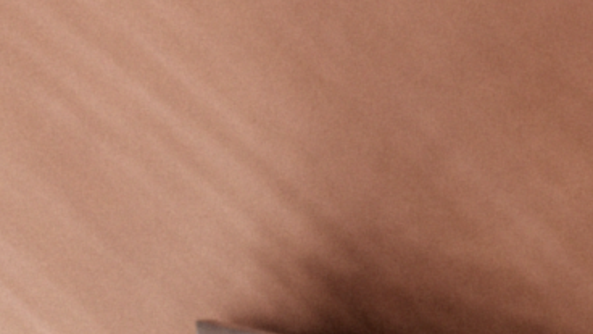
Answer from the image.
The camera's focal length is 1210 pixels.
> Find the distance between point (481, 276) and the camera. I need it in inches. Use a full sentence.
The estimated depth of point (481, 276) from the camera is 5.5 in.
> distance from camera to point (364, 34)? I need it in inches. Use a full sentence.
Measured from the camera, point (364, 34) is 5.0 in away.
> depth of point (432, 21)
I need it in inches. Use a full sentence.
The z-distance from the camera to point (432, 21) is 4.8 in.
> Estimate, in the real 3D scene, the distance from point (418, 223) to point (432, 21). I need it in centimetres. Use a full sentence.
Measured point to point, point (418, 223) and point (432, 21) are 2.6 cm apart.
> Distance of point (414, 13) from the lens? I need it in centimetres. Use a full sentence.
Looking through the camera, point (414, 13) is about 12.3 cm away.
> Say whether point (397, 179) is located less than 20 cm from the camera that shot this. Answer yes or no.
yes
